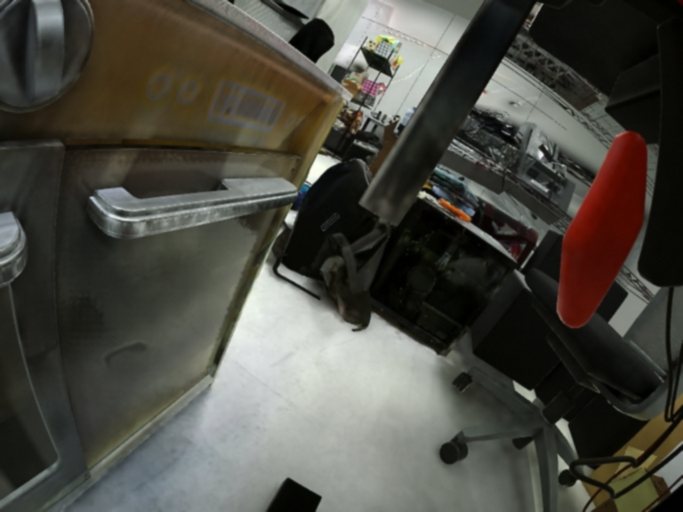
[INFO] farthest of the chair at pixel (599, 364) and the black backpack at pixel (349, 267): The black backpack
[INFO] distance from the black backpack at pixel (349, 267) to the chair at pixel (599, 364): 29.5 in
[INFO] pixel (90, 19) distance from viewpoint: 3.1 in
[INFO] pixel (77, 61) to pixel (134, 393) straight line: 14.5 in
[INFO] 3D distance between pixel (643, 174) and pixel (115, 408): 18.9 in
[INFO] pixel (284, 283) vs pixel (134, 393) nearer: Pixel (134, 393)
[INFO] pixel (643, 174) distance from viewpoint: 3.2 in
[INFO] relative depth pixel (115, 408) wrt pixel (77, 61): 7.8 in
